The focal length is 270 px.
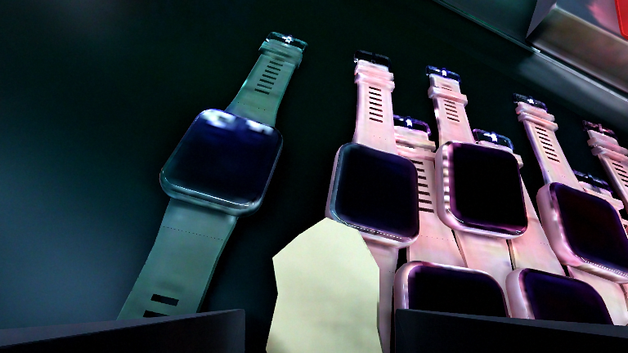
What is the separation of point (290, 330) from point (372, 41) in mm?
192

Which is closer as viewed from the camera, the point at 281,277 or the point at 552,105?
the point at 281,277

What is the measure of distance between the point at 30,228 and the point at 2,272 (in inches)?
0.56

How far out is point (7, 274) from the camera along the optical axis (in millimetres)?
83

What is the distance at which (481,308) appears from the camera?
92mm

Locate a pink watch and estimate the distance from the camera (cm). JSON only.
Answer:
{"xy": [487, 185], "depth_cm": 12.2}

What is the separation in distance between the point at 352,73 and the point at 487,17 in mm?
195

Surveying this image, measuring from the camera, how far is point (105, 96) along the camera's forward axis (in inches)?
4.91

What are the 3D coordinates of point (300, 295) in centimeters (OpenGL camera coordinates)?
(-0.4, -3.8, -8.7)

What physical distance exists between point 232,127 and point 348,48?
0.115m

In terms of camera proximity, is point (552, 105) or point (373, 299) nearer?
point (373, 299)

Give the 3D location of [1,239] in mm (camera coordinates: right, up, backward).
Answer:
(-99, -20, -87)

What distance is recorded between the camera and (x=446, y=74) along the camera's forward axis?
19.5cm

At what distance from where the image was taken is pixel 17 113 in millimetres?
111

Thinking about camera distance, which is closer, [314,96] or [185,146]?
[185,146]

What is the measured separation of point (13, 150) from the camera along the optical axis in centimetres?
10.3

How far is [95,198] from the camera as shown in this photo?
0.100 meters

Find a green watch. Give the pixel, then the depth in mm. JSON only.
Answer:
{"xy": [228, 179], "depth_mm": 101}

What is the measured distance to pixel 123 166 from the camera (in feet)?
0.357
